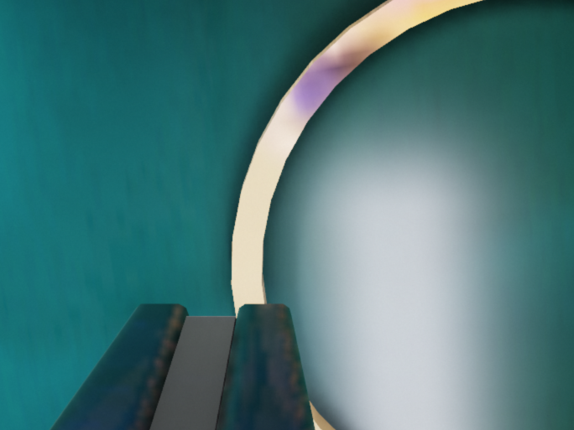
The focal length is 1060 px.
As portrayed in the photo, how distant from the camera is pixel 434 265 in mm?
154

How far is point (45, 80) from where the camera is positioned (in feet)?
0.484

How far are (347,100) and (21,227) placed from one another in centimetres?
5.0

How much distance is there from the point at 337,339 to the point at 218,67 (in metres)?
0.043

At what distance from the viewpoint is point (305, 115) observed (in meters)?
0.142

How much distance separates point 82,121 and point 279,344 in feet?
0.256

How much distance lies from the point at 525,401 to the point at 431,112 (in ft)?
0.153

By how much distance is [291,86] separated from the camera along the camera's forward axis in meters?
0.146

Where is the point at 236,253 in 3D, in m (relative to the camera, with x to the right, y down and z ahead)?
(-0.007, 0.005, 0.147)

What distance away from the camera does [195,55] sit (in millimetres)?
147

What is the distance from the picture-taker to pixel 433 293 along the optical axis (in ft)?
0.509

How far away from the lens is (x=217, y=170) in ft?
0.494

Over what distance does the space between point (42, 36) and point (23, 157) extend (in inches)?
0.67

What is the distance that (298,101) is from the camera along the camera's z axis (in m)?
0.142

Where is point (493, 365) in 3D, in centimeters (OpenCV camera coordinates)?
(3.1, 2.3, 15.8)

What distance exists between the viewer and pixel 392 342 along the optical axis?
157 mm

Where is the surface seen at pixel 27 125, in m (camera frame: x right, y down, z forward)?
(-0.036, -0.013, 0.149)
